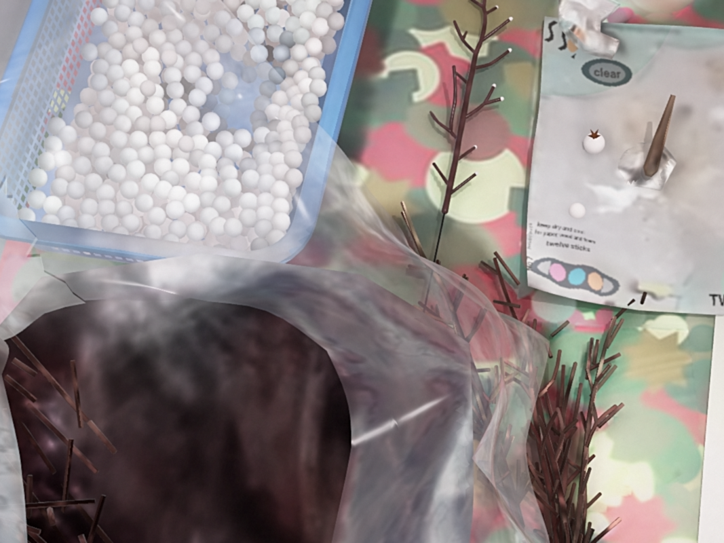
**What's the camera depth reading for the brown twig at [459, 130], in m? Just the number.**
0.892

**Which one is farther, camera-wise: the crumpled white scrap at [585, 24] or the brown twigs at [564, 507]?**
crumpled white scrap

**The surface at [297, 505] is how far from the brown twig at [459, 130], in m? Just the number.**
0.307

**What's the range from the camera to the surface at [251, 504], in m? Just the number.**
0.666

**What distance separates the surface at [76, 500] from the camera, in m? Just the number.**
0.655

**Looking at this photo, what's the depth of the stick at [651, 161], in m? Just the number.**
0.855

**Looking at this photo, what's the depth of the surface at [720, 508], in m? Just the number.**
0.776

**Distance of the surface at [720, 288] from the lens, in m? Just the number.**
0.837

